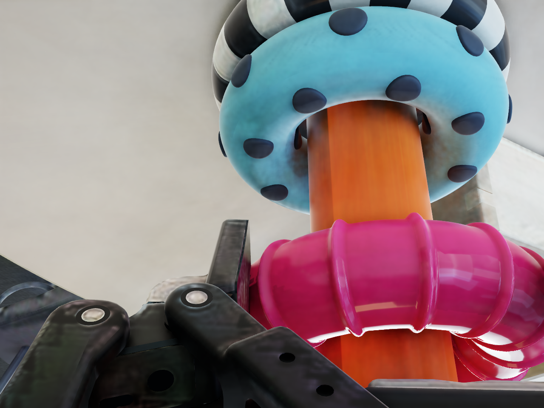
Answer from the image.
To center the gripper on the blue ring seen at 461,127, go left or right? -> Pretty sure it's right.
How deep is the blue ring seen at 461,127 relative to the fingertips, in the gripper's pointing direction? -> Estimated 3.2 cm.
